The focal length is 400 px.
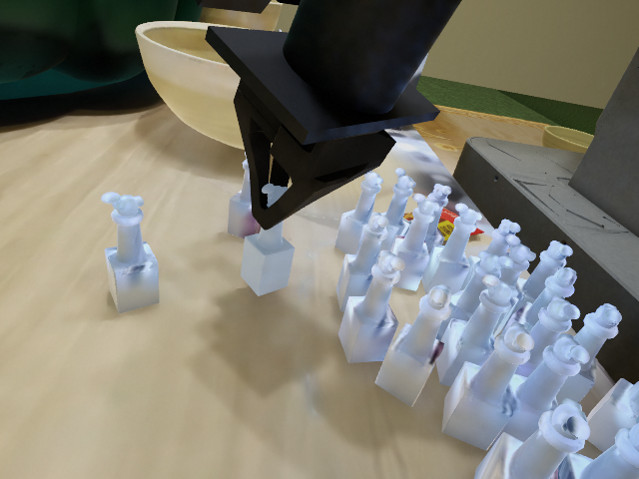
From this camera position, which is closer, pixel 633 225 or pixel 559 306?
pixel 559 306

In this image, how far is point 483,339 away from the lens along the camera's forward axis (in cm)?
22.6

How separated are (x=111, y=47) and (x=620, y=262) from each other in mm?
612

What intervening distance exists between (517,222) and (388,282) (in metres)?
0.395

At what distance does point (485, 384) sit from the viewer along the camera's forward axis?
0.197 meters

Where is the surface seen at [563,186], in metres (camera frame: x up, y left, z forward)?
(0.077, -0.352, 0.582)

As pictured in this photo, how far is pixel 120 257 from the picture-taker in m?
0.231

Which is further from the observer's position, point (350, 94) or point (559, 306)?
point (559, 306)

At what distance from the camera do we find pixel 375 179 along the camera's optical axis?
1.007 feet

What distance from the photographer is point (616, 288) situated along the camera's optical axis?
0.383m

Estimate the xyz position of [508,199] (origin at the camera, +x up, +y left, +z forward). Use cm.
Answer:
(5.6, -26.3, 56.1)

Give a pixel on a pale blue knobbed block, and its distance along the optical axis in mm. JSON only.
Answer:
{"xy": [472, 414], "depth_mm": 201}

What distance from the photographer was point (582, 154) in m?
0.759

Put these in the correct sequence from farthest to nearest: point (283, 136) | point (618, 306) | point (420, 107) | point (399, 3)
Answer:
point (618, 306) > point (420, 107) > point (283, 136) > point (399, 3)

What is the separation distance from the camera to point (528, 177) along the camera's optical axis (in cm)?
58.8

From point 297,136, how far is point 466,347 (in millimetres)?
154

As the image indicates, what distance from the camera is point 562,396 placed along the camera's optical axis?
232 mm

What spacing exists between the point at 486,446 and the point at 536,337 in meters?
0.063
